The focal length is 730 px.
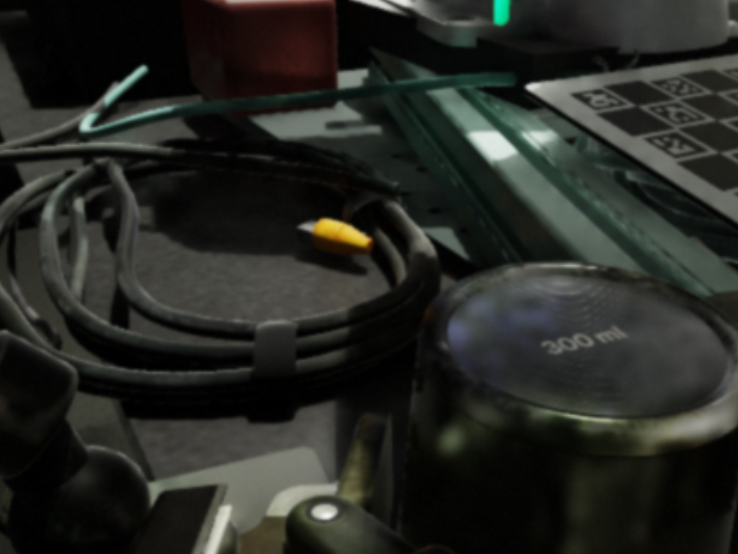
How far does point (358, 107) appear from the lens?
1.621 ft

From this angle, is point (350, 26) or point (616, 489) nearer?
point (616, 489)

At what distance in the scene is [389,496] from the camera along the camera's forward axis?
0.152m

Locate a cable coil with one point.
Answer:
(171, 363)

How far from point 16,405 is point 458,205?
21.8 centimetres

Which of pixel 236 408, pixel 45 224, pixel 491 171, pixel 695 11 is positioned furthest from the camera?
pixel 695 11

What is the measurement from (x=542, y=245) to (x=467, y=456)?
0.123 meters

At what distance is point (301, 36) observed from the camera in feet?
1.519

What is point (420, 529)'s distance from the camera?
0.420 ft

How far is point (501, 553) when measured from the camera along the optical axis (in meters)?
0.113

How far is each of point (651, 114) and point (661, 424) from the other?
0.187 metres

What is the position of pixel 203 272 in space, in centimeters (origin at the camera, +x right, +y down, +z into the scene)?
(-6.6, -0.1, 30.3)

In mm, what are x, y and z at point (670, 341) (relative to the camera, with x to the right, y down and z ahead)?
(52, 11, 123)

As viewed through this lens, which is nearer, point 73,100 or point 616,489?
point 616,489

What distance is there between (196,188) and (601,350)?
0.302 m

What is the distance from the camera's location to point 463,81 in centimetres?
34.8

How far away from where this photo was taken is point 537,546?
0.359 ft

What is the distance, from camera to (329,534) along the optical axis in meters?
0.106
